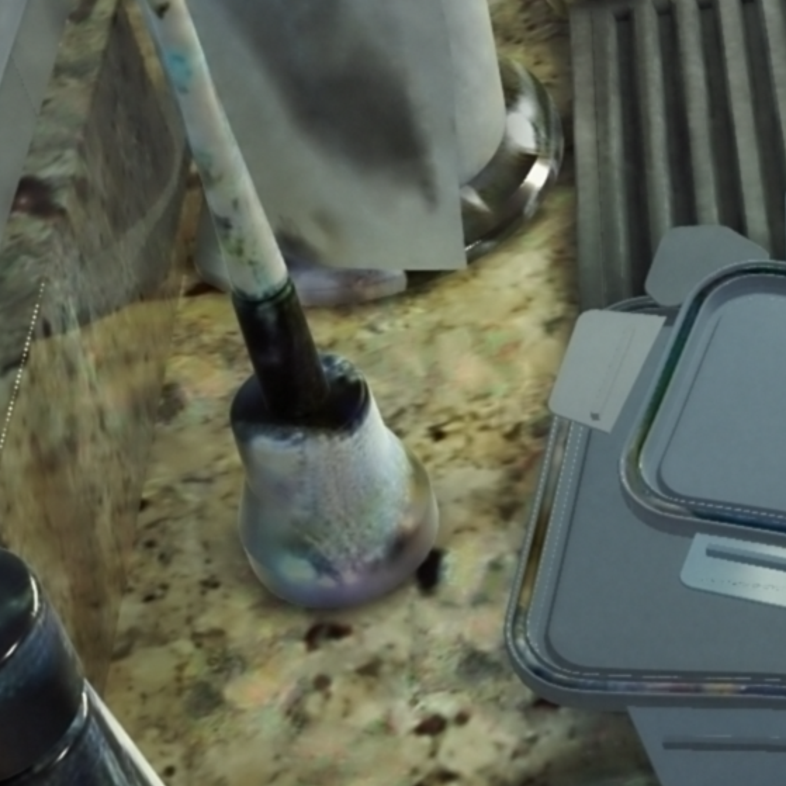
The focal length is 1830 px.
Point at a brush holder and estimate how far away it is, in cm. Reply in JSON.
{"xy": [352, 523], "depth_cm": 64.2}
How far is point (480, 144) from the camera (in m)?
0.783
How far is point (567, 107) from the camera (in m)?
0.841
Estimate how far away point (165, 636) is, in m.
0.670
